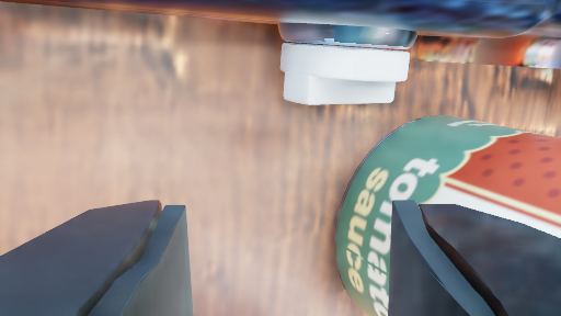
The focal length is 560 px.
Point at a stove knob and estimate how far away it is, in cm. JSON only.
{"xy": [309, 68], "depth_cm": 11.2}
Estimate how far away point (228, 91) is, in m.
0.131
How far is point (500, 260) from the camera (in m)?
0.049
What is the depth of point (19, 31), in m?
0.108
